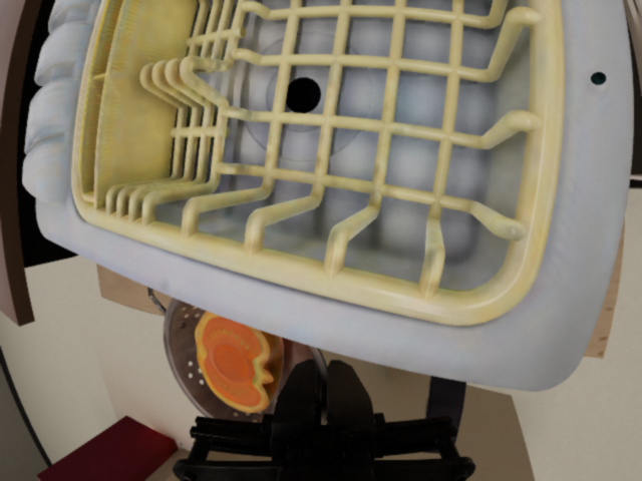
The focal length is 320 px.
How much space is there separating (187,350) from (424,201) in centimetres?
15.3

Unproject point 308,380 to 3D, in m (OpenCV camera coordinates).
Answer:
(-0.005, 0.058, 0.125)

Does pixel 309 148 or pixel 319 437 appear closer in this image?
pixel 319 437

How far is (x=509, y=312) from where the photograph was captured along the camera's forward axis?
72mm

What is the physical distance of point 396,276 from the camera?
0.346 ft

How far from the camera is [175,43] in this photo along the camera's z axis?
4.94 inches

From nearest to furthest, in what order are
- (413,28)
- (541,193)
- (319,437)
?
(541,193)
(319,437)
(413,28)

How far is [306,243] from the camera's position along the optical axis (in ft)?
0.43

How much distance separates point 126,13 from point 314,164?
4.41 inches

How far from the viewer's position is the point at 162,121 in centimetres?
13.5

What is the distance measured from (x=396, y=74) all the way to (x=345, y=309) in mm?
93

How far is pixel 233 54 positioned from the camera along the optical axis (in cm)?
12.4

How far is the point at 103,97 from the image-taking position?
104mm

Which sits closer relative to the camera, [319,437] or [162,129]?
[319,437]

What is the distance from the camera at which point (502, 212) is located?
0.09m

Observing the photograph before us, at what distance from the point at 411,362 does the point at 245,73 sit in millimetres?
147

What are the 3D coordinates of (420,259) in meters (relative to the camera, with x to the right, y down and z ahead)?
(0.041, 0.008, 0.127)

